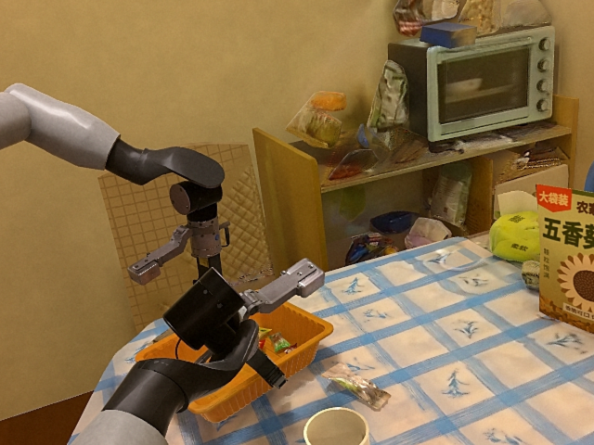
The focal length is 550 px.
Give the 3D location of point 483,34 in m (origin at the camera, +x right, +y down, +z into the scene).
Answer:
(0.576, -0.582, 1.714)

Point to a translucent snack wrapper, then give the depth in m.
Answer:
(374,400), 0.833 m

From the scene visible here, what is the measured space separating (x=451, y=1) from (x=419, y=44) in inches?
6.28

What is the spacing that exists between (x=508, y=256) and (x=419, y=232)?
2.249 ft

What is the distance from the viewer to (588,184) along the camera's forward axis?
918mm

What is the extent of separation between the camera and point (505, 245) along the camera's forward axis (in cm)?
114.8

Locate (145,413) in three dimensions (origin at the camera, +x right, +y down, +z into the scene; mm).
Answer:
(-134, 168, 487)

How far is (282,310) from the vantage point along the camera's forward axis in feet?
3.325

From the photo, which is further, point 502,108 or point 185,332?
point 502,108

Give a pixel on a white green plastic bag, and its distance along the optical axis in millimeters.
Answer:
[387, 111], 1838 millimeters

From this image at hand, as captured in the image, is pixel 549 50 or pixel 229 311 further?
pixel 549 50

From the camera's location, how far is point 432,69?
5.486ft

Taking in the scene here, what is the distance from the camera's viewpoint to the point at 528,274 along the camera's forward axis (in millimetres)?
1054

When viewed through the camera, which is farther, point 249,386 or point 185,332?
point 249,386

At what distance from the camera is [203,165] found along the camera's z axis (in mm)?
970

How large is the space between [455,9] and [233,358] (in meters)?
1.449

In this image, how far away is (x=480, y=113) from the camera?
69.62 inches

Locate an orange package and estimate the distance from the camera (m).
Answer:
(331, 105), 1.781 m

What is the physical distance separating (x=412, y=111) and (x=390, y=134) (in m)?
0.109

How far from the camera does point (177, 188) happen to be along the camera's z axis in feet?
3.167
